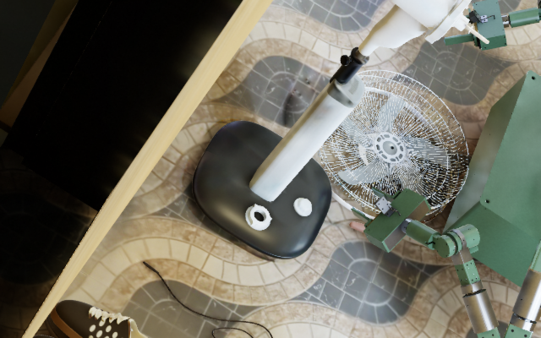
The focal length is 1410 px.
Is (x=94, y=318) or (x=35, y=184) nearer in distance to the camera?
(x=94, y=318)

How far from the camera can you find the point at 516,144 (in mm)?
3658

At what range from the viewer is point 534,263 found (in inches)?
127.91

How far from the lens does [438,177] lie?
3819 mm

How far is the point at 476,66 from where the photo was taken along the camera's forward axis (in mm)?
4112

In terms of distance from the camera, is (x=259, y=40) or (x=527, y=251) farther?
(x=259, y=40)

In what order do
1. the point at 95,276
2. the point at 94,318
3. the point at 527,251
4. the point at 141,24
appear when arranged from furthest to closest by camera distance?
the point at 527,251, the point at 95,276, the point at 94,318, the point at 141,24

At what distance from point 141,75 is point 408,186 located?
1047 millimetres

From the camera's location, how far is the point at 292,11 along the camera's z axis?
12.838ft

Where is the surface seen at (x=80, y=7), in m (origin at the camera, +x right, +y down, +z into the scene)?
(-0.386, -0.329, 2.870)

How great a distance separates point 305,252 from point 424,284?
1.115ft

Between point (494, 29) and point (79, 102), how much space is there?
130.1 cm

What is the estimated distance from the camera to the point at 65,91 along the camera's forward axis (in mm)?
3054

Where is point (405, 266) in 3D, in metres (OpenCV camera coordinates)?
(0.348, 0.252, 3.636)

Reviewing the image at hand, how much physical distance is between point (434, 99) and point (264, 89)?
536 millimetres

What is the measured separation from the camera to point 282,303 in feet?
11.225

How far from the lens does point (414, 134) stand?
387.7cm
